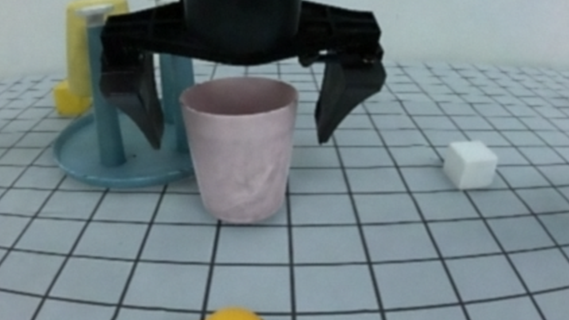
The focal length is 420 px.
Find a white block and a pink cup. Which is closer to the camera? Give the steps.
White block: pixel (471, 165), depth ≈ 29.5 cm
Pink cup: pixel (258, 124), depth ≈ 23.7 cm
Depths: 23.7 < 29.5
Closer to the camera: pink cup
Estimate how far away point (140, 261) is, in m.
0.249
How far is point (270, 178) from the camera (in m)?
0.262
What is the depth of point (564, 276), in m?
0.207
